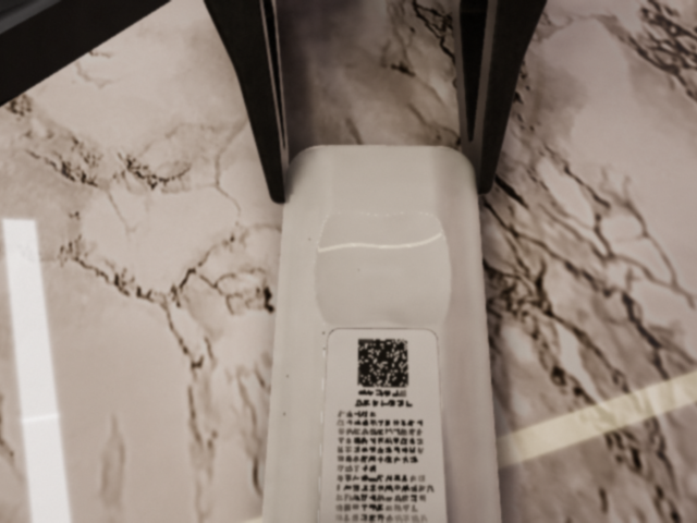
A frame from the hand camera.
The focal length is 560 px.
How far is the spot at x=35, y=450 from where the picture was taken?
(A) 0.14 m (B) 1.41 m (C) 0.30 m (D) 0.65 m
Answer:
A
How far is the spot at x=236, y=379 from where the picture was taken?
(A) 0.07 m (B) 0.29 m (C) 0.14 m
Answer:
C
How far is the spot at x=182, y=227 from where the picture was taken?
(A) 0.06 m (B) 0.16 m (C) 0.10 m (D) 0.04 m
Answer:
B
How far is the spot at x=399, y=219 from where the picture was taken?
(A) 0.07 m (B) 0.14 m
Answer:
B
How far is the spot at x=10, y=489 from where the picture was taken?
(A) 0.06 m (B) 0.14 m (C) 0.03 m
Answer:
B
